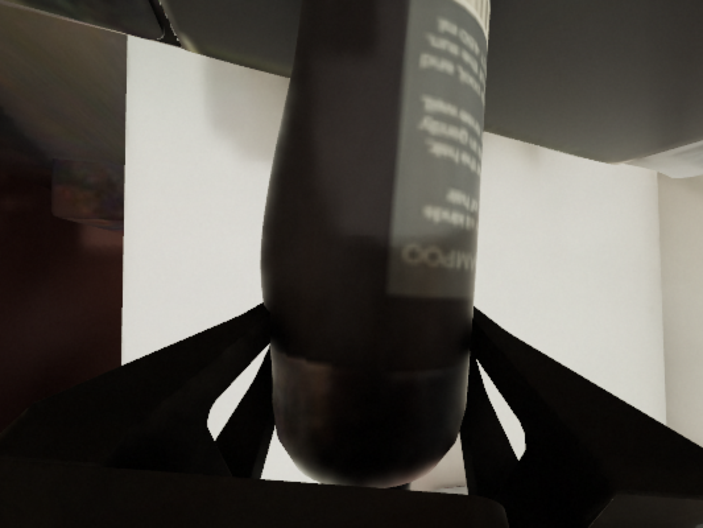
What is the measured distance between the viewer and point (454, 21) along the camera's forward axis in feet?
0.25

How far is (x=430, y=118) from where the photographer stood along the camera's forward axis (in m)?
0.07

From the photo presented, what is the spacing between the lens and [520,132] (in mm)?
214

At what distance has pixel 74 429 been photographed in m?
0.04

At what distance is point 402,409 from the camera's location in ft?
0.22

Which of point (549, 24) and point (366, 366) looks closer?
point (366, 366)

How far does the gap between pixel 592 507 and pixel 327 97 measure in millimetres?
95

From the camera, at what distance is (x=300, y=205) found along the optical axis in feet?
0.26

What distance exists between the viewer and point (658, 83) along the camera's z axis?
15.0 cm

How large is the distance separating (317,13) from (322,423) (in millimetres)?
110

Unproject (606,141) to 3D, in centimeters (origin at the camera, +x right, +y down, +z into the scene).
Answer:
(20.0, -9.5, 21.5)

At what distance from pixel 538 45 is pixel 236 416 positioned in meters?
0.20

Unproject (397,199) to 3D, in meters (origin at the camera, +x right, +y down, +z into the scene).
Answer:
(0.012, -0.016, 0.072)

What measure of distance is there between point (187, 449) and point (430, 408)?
0.167 ft

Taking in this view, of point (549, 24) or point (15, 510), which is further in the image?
point (549, 24)

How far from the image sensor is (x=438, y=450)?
0.07m

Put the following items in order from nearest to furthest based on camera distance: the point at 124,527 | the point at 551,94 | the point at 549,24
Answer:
the point at 124,527, the point at 549,24, the point at 551,94

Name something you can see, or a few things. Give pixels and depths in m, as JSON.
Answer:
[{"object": "black pump bottle", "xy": [379, 226], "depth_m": 0.072}]
